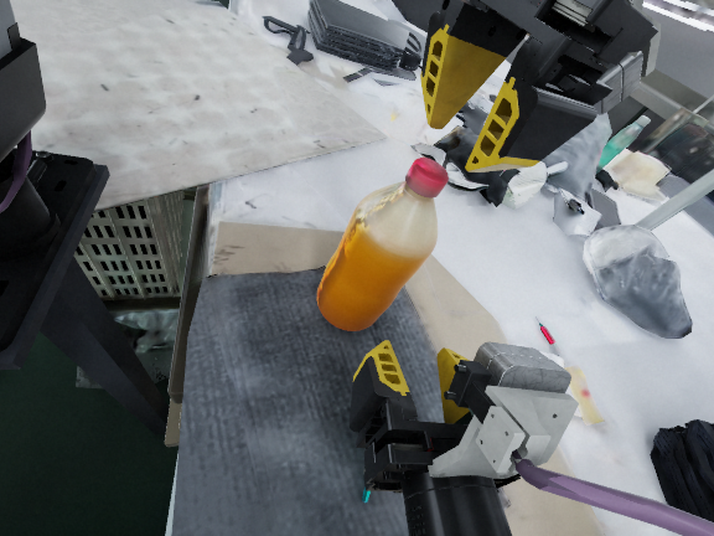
Prompt: Tell me the distance between pixel <331, 26> and the grey plastic bag seen at <643, 281>. Report lengths in inches.
Response: 41.6 in

Prompt: From the camera, how far is the grey plastic bag seen at <643, 281> in inches?
Response: 22.5 in

Prompt: depth from camera for the orange bottle seen at <345, 295>
Report lengths in inches.
Response: 12.4 in

Prompt: Could you figure out which of pixel <11, 237> and pixel <331, 26> is farther away?
Response: pixel <331, 26>

Prompt: Which object lies further away from the lens, the white scrap seen at <579, 216> or pixel <185, 514>?
Response: the white scrap seen at <579, 216>

Prompt: Let me know the depth of pixel <665, 277>. Report lengths in inches.
Response: 22.8 in

Prompt: How far does pixel <215, 379> lie from the point of view of this shot in inches?
Response: 11.4 in

Prompt: Verify: pixel <16, 356> has smaller depth from the camera than pixel <579, 137>. Reply YES or NO.
Response: YES

